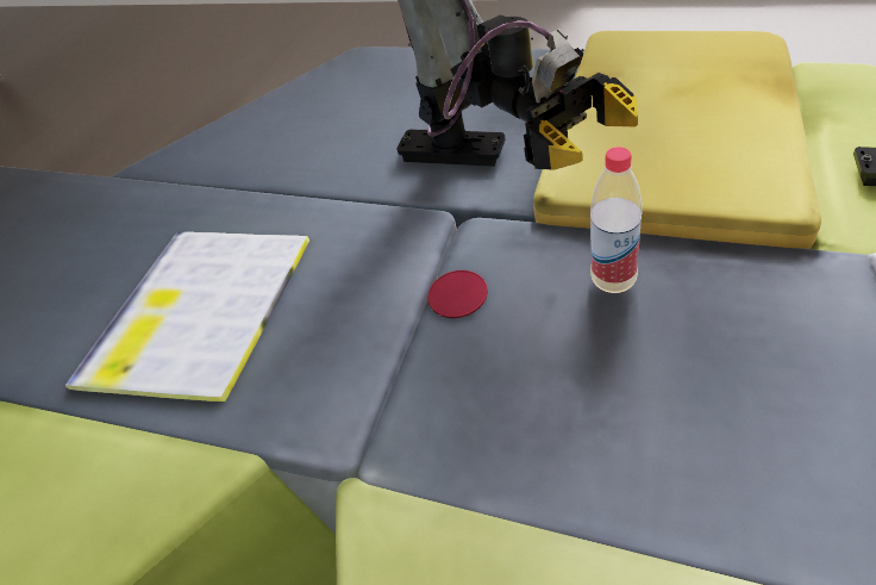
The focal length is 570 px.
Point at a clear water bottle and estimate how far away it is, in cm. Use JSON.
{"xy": [617, 203], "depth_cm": 70.6}
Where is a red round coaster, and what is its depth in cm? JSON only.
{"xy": [462, 296], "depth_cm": 84.9}
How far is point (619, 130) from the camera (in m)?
1.03
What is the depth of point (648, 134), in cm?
101.2
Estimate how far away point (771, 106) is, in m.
1.03
